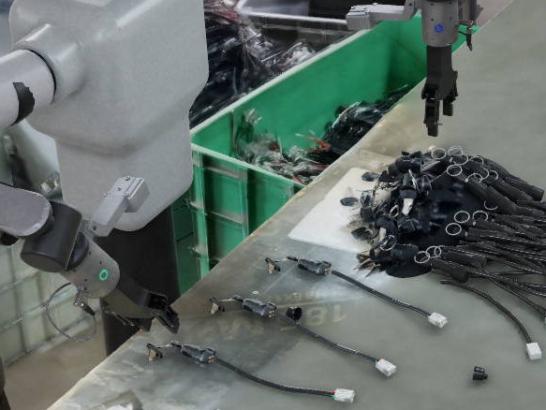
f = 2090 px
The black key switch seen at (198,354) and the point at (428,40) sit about 67 centimeters from each other.
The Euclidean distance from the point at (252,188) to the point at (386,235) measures 62 centimeters.
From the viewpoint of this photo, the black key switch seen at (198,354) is 289 centimeters away.
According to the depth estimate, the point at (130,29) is 293 centimeters from the camera.
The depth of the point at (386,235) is 315 centimeters.
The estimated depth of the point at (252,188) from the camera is 373 centimeters.
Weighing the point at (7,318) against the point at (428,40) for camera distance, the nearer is the point at (428,40).
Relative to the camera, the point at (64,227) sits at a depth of 252 centimeters.
